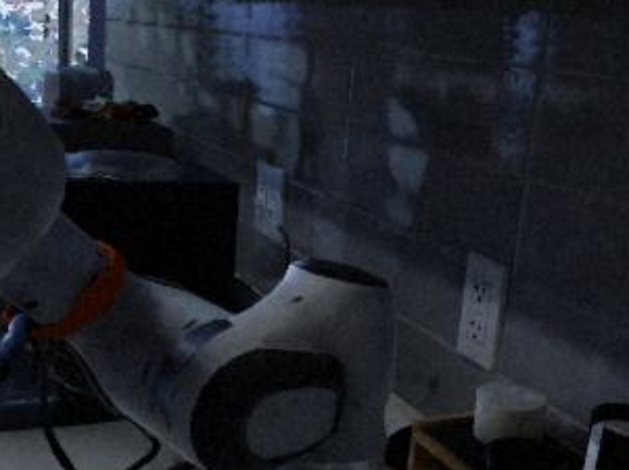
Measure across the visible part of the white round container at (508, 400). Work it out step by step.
Actual size ≈ 6.1 cm
Opposite edges: (474, 413), (544, 413)
Size in the image = 544 - 474 = 70 px
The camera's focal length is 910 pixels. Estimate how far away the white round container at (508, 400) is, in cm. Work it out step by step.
Distance = focal length · actual size / size in the image = 910 · 6.1 / 70 = 79.3 cm
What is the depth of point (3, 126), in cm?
39.7
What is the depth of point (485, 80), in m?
0.93
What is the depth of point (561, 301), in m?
0.84
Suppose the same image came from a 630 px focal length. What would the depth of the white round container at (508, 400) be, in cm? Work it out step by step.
Distance = focal length · actual size / size in the image = 630 · 6.1 / 70 = 54.9 cm
